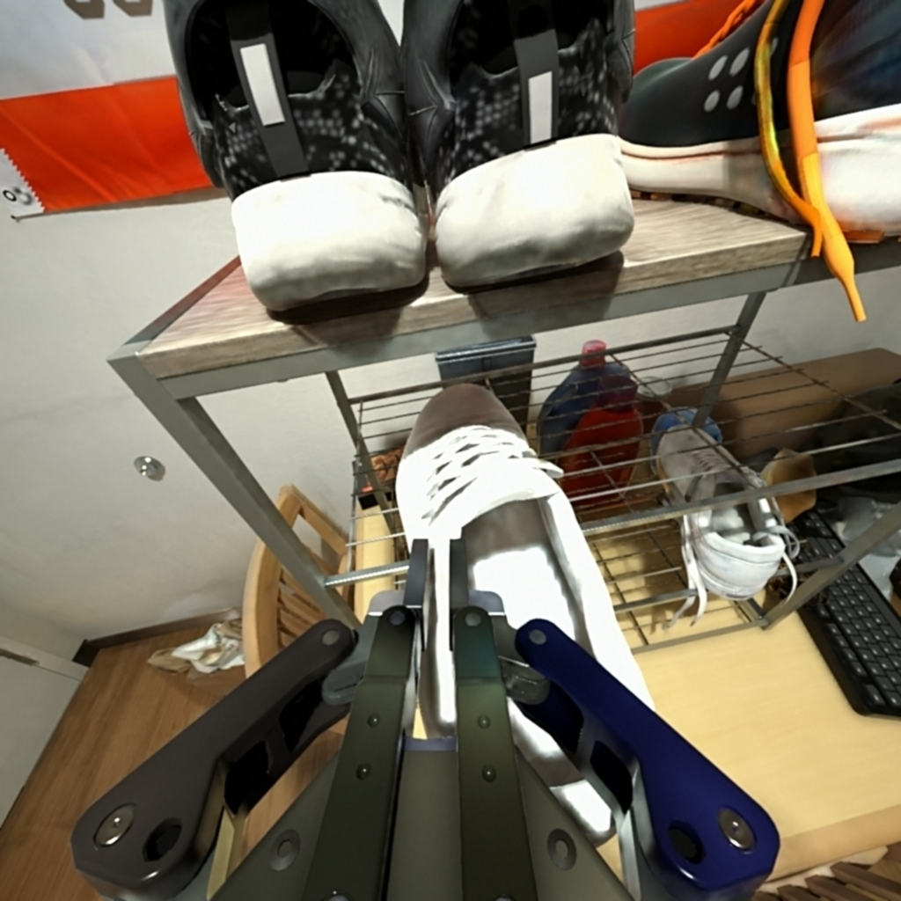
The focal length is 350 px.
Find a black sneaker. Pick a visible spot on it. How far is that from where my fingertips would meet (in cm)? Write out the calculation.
Where the fingertips would meet: at (439, 558), depth ≈ 15.1 cm
Black sneaker: at (534, 69), depth ≈ 10.3 cm
Forward = object depth - fingertip depth = 10.3 - 15.1 = -4.8 cm
Right of the fingertips ≈ 2.9 cm
Down from the fingertips ≈ -15.9 cm
Straight-line distance = √(forward² + right² + down²) = √((-4.8)² + 2.9² + (-15.9)²) = 16.9 cm
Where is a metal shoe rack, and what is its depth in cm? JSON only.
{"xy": [164, 366], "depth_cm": 15.2}
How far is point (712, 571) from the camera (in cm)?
41.4
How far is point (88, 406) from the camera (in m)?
0.820
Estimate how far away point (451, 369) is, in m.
0.747
